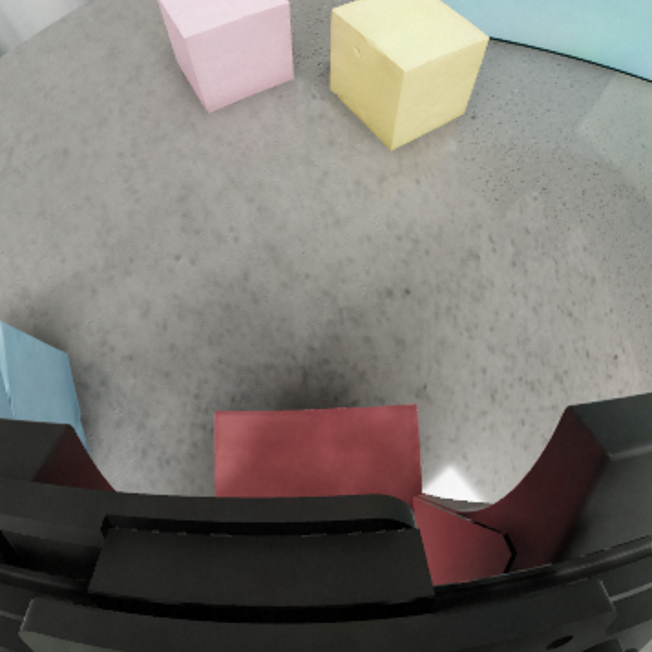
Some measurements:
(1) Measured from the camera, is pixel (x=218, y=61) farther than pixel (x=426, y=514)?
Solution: Yep
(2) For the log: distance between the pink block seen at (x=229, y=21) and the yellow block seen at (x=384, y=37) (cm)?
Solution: 8.0 centimetres
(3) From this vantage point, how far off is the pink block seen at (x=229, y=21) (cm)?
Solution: 20.0 centimetres
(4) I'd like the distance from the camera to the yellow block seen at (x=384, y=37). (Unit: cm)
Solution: 19.5 centimetres
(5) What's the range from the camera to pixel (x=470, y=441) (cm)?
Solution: 20.7 centimetres
